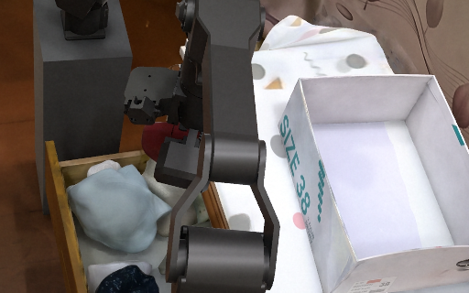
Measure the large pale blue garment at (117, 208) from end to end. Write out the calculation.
Physical size ≈ 15.4 cm
Edges: (88, 176), (150, 245)
Size in pixels = √((150 − 88)² + (245 − 176)²) = 93 px
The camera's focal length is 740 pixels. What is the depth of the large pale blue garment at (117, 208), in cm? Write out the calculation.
Depth = focal length × physical size ÷ size in pixels = 740 × 15.4 ÷ 93 = 122.5 cm
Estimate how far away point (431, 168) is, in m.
1.136
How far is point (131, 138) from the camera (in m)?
1.678
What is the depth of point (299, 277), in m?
1.011
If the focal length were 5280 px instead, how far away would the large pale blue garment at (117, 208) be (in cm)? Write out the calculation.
Depth = focal length × physical size ÷ size in pixels = 5280 × 15.4 ÷ 93 = 874.3 cm
